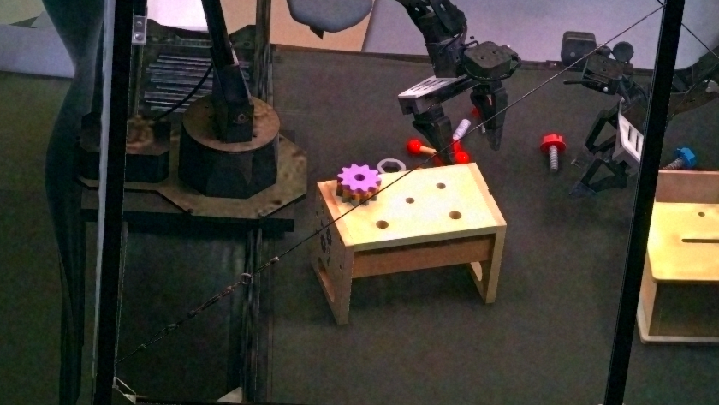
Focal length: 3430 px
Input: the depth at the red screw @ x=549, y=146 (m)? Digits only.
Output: 4.52
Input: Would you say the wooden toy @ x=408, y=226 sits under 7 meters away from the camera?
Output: Yes
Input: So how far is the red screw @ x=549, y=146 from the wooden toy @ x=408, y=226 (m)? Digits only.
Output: 0.39
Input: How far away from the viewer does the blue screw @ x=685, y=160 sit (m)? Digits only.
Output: 4.51
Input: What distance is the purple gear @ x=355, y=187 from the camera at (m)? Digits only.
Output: 4.20
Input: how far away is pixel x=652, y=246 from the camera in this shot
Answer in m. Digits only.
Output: 4.23
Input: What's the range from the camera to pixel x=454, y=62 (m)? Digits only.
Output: 4.28
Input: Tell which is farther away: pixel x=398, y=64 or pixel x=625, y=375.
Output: pixel x=398, y=64
